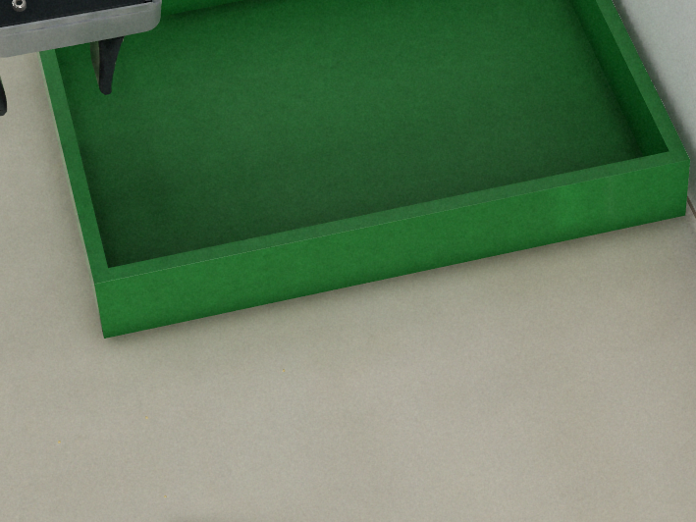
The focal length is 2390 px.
- Can you tell how far the surface at (x=53, y=263) is from the camera? [cm] Answer in a sentence.
- It's 116.9 cm away.
- Tell me the distance between the surface at (x=532, y=80) and the surface at (x=84, y=283). [cm] Answer in a sentence.
- My estimate is 25.8 cm.
- What's the z-distance of the surface at (x=47, y=160) from the camera? [cm] Tell me briefly.
- Close to 121.8 cm.
- What depth would a depth sensor at the camera report for the surface at (x=677, y=316)? [cm] Tell me briefly.
- 112.8 cm.
